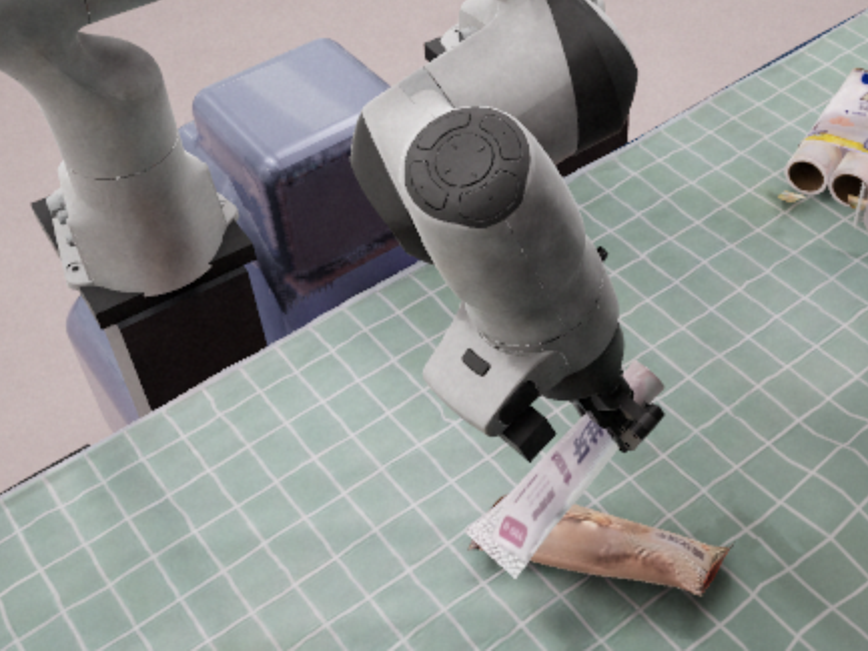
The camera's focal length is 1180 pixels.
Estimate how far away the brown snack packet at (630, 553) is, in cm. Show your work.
Real size ≈ 4.4 cm
Edges: (625, 578), (638, 523)
Size in the image = √((638 - 625)² + (578 - 523)²) = 57 px
Distance from the camera = focal length × real size / size in the image = 1180 × 4.4 / 57 = 91.1 cm
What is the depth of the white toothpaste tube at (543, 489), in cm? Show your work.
Real size ≈ 4.3 cm
Edges: (527, 472), (566, 512)
Size in the image = √((566 - 527)² + (512 - 472)²) = 56 px
Distance from the camera = focal length × real size / size in the image = 1180 × 4.3 / 56 = 90.6 cm
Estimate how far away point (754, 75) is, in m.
1.41
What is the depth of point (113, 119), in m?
1.04
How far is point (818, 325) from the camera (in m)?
1.12
